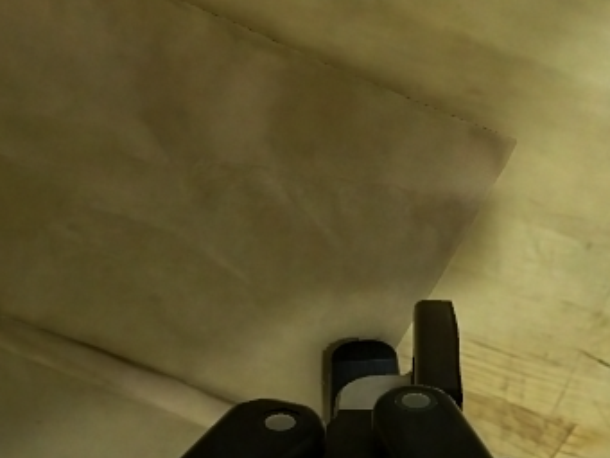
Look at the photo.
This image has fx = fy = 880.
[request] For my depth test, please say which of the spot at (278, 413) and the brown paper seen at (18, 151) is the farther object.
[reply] That's the brown paper seen at (18, 151).
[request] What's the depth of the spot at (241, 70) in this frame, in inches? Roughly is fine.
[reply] Around 9in.
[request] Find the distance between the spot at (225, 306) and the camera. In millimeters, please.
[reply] Looks like 278mm.
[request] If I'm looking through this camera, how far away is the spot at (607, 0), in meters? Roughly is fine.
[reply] It's 0.21m away.
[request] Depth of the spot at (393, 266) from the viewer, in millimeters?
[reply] That's 262mm.
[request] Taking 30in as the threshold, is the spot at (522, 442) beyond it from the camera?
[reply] No.
